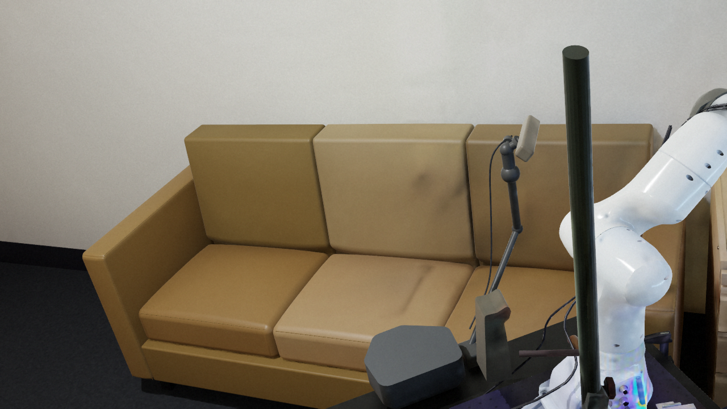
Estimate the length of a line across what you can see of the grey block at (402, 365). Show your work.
Actual span ≈ 21.5 cm
Edges: (368, 379), (458, 344)
Span in the image = √((458 - 368)² + (379 - 344)²) = 97 px
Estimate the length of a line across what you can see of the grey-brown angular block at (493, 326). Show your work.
Actual span ≈ 18.6 cm
Edges: (492, 291), (495, 381)
Span in the image = √((495 - 492)² + (381 - 291)²) = 90 px
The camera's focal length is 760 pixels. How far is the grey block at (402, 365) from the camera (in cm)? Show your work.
Distance from the camera = focal length · actual span / span in the image = 760 · 21.5 / 97 = 168.5 cm
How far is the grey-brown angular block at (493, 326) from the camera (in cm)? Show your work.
Distance from the camera = focal length · actual span / span in the image = 760 · 18.6 / 90 = 157.1 cm
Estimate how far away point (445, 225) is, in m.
2.672
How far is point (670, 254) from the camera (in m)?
2.068
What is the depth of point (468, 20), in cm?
244.5
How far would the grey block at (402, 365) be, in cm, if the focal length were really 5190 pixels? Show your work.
Distance from the camera = focal length · actual span / span in the image = 5190 · 21.5 / 97 = 1150.4 cm
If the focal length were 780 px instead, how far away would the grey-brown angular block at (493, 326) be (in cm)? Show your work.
Distance from the camera = focal length · actual span / span in the image = 780 · 18.6 / 90 = 161.2 cm
